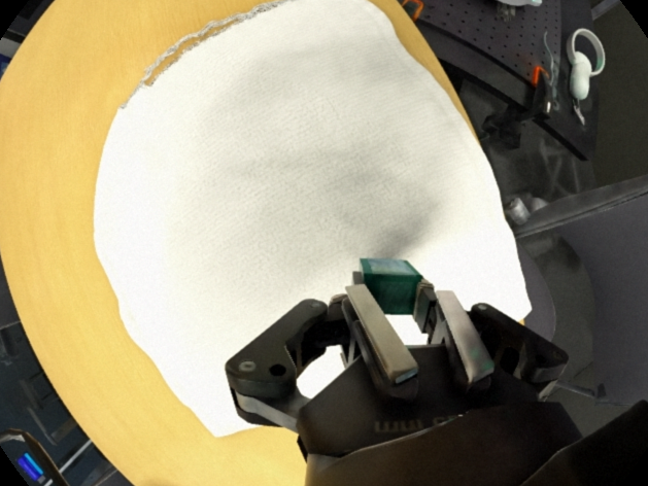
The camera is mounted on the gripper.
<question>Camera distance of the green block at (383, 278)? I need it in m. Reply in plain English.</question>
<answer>It's about 0.148 m away.</answer>
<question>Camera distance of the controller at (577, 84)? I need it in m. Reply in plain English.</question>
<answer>It's about 0.238 m away.</answer>
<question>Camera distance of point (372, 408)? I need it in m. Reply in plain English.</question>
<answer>It's about 0.064 m away.</answer>
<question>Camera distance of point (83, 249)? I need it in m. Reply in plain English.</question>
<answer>It's about 0.248 m away.</answer>
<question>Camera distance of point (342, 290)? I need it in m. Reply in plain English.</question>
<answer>It's about 0.229 m away.</answer>
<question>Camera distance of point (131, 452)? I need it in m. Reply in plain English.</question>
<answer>It's about 0.316 m away.</answer>
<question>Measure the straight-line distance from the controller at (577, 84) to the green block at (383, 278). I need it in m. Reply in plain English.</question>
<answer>Best guess: 0.499 m.</answer>
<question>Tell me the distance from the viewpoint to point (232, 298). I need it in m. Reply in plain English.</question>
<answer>0.237 m from the camera.</answer>
